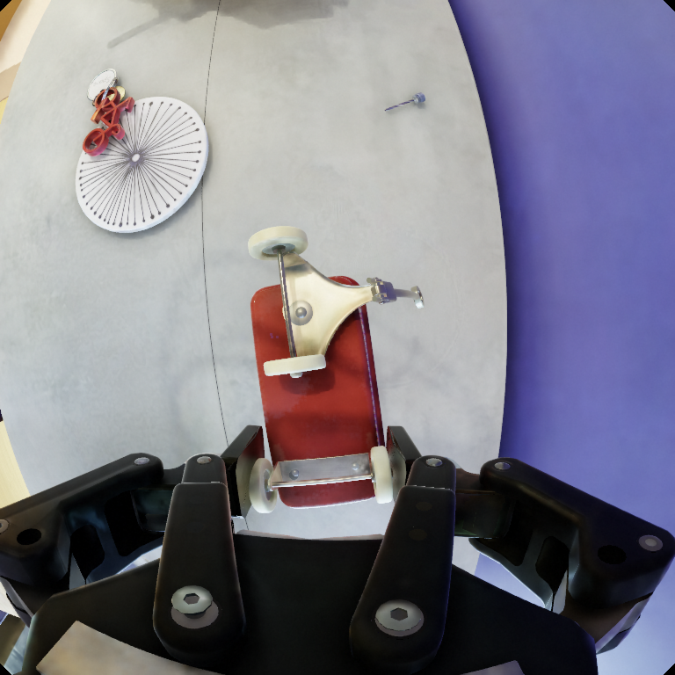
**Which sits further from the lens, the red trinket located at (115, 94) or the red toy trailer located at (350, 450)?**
The red trinket.

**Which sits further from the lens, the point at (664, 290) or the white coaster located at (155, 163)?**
The white coaster located at (155, 163).

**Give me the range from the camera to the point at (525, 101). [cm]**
17.5 centimetres.

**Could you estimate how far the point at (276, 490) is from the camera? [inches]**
4.5 inches.

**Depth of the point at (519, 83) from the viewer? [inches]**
6.7 inches.

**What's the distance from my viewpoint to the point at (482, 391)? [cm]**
24.0 centimetres.

